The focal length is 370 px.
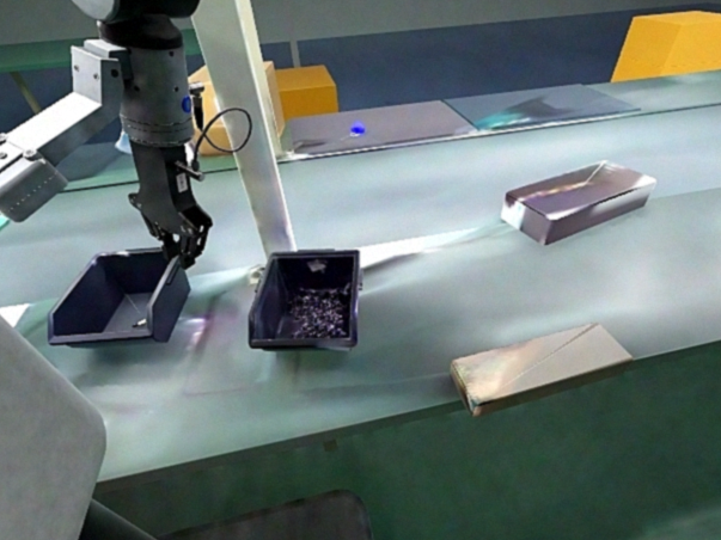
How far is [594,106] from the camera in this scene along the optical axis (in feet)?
3.629

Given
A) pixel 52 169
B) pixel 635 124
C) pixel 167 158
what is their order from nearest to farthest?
pixel 52 169 → pixel 167 158 → pixel 635 124

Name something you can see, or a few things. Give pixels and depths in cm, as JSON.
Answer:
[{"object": "black bin", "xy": [272, 331], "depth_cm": 47.9}, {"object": "beige rectangular block", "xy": [525, 378], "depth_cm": 39.7}, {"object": "shiny rectangular block", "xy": [582, 197], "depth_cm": 62.8}]

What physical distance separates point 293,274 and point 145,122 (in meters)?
0.271

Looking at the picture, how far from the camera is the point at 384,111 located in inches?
46.40

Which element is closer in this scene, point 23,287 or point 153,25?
point 153,25

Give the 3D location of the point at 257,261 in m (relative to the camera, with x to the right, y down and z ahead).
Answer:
(-0.178, -0.014, 0.644)

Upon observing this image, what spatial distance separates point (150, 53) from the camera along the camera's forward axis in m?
0.284

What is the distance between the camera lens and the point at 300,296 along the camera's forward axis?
21.84 inches

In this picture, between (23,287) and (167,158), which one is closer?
(167,158)

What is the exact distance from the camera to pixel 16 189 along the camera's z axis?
24.5 centimetres

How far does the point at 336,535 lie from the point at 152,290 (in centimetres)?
58.2

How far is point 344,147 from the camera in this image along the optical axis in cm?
97.6

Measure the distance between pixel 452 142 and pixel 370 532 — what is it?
93.6 centimetres

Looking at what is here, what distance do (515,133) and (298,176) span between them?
0.608 meters

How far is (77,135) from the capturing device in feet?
0.885

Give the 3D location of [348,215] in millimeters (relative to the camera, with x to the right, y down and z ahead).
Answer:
(-23, -106, 741)

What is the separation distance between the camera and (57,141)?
0.856 feet
